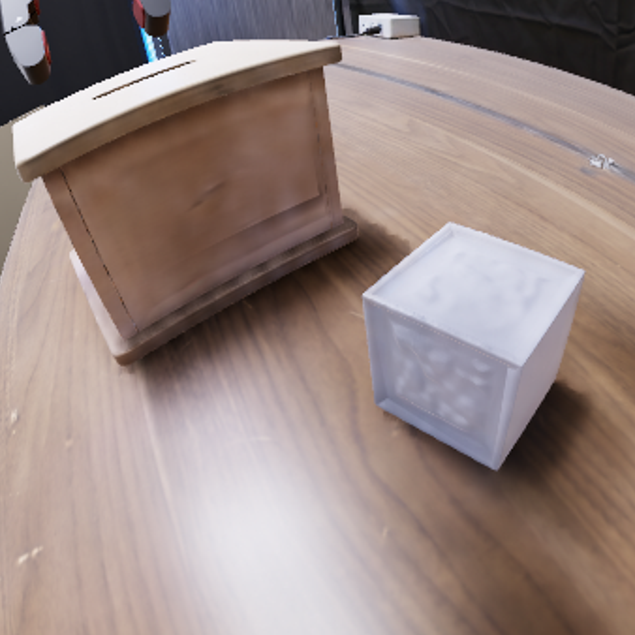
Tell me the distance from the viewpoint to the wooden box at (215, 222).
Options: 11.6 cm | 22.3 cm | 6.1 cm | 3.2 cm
22.3 cm

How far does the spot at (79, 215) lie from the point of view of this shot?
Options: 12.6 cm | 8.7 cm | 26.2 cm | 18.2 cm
18.2 cm

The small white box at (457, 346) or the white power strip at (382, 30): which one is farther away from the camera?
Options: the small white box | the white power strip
the white power strip

